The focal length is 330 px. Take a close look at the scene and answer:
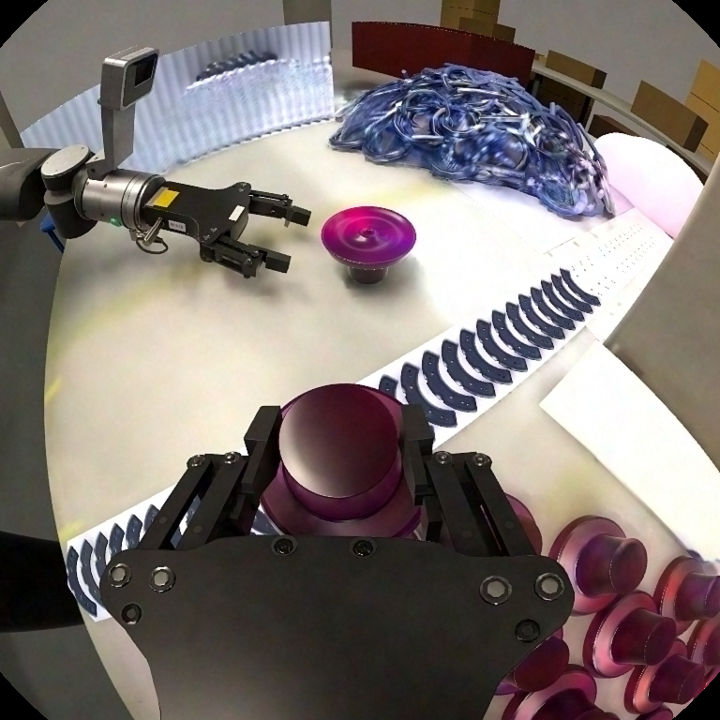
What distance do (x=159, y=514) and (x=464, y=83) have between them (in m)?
0.541

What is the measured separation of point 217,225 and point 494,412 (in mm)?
266

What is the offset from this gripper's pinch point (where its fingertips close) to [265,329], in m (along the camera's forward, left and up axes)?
(0.155, 0.072, 0.049)

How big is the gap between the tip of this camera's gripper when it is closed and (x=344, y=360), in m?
0.142

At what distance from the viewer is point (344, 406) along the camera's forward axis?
0.100 metres

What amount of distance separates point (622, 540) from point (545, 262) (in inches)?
11.16

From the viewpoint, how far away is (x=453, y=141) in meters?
0.359

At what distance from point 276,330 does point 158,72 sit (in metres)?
0.484

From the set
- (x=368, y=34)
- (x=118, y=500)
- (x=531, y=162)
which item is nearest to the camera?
(x=118, y=500)

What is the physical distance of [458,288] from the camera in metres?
0.288

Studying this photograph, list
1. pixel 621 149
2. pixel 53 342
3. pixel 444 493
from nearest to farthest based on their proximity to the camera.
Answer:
1. pixel 444 493
2. pixel 53 342
3. pixel 621 149

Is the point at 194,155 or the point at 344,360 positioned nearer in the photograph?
the point at 344,360

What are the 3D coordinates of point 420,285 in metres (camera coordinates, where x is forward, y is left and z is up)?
(0.289, -0.055, 0.068)

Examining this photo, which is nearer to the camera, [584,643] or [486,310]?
[584,643]

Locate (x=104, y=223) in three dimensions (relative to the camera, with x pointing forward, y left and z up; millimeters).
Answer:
(374, 401, 214)

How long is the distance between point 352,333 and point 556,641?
10.22 inches

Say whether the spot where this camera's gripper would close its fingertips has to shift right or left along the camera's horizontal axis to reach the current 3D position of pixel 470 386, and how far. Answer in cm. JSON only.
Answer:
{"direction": "right", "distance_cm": 8.9}

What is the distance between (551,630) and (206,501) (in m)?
0.077

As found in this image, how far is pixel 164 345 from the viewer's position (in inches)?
10.18

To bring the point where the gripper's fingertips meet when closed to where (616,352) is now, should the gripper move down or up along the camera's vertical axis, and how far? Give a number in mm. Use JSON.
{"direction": "up", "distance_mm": 29}

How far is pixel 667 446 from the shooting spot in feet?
0.508

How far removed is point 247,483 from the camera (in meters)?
0.076

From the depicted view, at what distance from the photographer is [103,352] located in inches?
10.05

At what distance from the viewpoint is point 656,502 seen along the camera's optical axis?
0.170m

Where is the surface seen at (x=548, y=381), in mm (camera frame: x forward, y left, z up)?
(240, -156, -17)

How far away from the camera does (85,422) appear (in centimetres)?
21.9

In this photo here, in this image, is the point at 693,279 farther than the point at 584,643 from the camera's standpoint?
No
